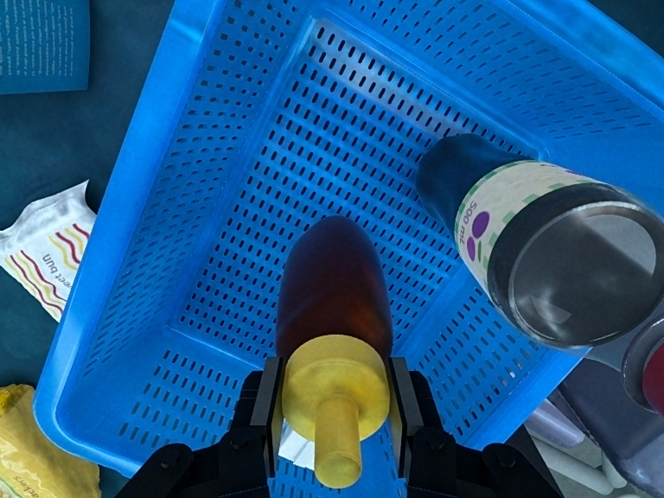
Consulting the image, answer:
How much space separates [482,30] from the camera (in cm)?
20.9

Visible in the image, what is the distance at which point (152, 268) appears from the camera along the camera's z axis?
27.2 cm

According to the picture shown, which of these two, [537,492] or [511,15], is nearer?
[537,492]

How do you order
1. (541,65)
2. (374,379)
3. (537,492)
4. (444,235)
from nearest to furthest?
(537,492), (374,379), (541,65), (444,235)

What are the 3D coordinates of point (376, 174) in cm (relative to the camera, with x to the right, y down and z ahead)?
(3.2, -5.4, 30.3)

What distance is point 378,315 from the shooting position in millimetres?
180

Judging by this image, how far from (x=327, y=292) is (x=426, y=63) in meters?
0.18

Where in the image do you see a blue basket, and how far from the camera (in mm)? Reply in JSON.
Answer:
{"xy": [584, 92], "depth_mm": 213}

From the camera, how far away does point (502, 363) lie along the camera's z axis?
0.897 ft

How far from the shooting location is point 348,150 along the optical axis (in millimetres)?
297

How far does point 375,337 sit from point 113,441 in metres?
0.21

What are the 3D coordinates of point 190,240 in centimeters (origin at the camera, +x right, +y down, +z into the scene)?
(-10.1, -0.6, 30.2)

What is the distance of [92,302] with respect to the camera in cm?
22.6

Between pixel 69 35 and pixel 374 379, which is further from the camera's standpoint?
pixel 69 35

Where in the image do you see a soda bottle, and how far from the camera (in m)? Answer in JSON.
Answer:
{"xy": [554, 220], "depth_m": 0.135}

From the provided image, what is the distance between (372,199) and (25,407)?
1.114 feet

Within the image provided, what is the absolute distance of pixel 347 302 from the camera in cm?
17.6

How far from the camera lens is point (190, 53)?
7.14 inches

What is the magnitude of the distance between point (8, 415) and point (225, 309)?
19.3 cm
